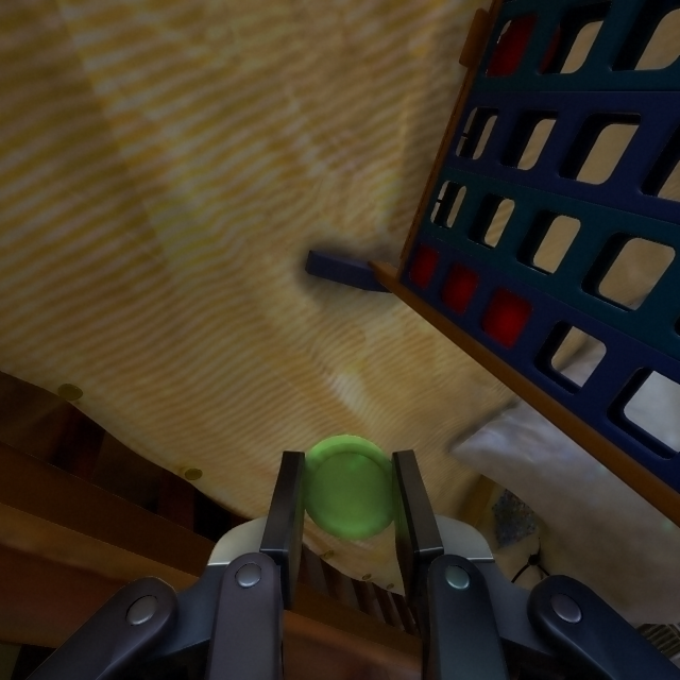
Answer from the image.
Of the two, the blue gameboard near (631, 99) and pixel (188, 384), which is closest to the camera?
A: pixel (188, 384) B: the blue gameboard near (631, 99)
B
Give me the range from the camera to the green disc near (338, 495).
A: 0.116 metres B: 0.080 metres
A
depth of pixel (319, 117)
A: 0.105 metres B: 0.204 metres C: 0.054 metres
B
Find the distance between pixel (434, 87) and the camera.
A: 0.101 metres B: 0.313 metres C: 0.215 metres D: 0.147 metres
C
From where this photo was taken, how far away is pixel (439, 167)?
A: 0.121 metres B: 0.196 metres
B
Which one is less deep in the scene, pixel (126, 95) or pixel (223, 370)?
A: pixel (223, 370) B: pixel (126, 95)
B
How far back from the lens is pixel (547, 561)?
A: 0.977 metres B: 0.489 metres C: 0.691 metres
C
